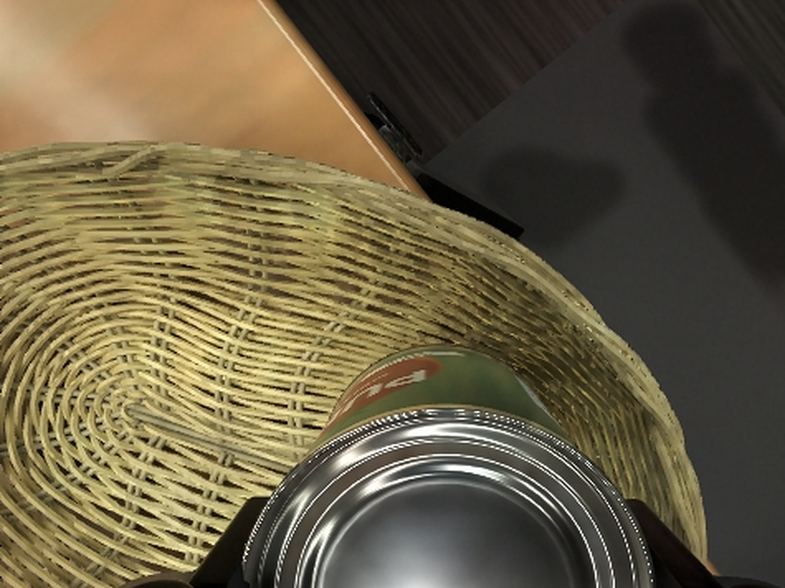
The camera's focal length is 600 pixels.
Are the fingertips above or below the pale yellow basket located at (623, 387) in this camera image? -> In the camera image, the fingertips are below the pale yellow basket located at (623, 387).
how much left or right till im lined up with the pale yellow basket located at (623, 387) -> It's 0.045 m to the right.
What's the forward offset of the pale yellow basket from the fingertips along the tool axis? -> The pale yellow basket is 0.022 m ahead.
